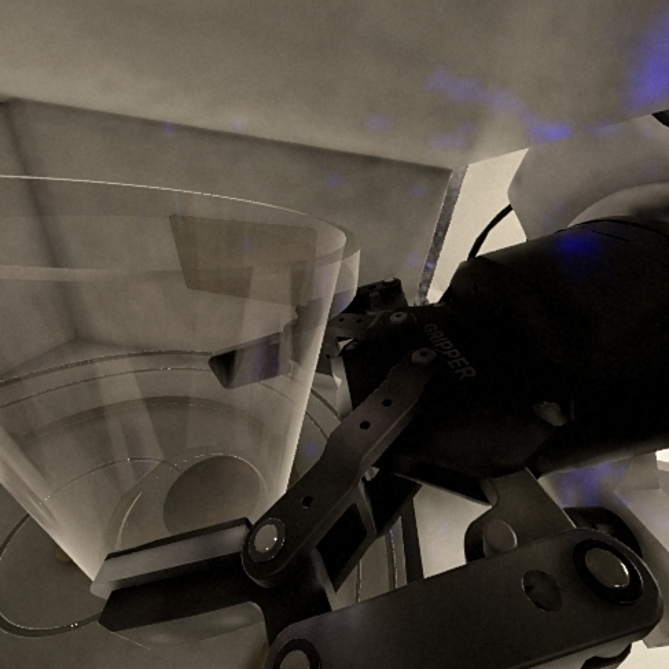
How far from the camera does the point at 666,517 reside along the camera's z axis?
101mm

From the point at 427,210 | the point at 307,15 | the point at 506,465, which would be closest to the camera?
the point at 307,15

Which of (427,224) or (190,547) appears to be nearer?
(190,547)

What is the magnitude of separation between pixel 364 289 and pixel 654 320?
106 millimetres

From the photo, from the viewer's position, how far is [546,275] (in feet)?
0.23

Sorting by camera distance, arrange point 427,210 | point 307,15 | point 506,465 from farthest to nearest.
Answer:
1. point 427,210
2. point 506,465
3. point 307,15

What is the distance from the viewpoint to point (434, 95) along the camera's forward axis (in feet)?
0.18

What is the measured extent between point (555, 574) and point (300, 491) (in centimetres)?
4.7

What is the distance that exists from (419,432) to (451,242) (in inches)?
71.94

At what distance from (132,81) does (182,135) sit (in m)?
0.10

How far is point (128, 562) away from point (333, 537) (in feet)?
0.15

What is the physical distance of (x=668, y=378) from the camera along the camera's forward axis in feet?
0.20

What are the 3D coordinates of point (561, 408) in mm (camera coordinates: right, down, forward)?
(55, 18, 67)

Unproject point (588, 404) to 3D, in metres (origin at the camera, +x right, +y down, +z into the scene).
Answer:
(0.058, 0.016, 0.063)

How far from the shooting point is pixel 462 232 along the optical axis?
64.05 inches

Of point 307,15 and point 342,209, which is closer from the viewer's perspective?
point 307,15

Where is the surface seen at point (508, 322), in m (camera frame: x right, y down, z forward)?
(0.050, -0.004, 0.078)

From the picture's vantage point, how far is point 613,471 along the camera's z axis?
0.356 ft

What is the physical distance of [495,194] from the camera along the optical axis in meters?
1.51

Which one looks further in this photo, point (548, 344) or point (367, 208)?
point (367, 208)

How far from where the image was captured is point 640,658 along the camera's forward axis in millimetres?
151

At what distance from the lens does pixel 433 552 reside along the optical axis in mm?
181

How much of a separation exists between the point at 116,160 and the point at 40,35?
0.16 metres
